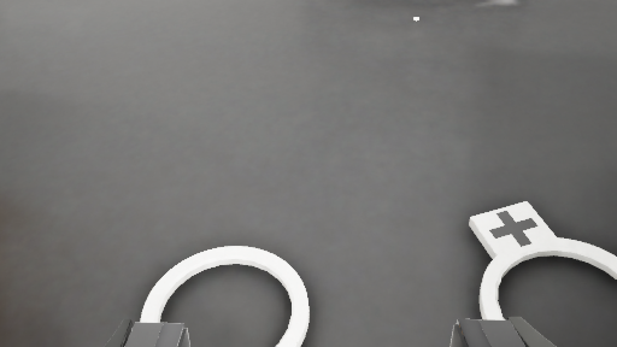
Should you shift left or right to be lined up with the cross tag @ column 504, row 237?

right

Range to the spot at column 385, row 195?

0.273 m

What is the projected distance from the fingertips to the cross tag @ column 504, row 237 along the approach direction?

0.122 m

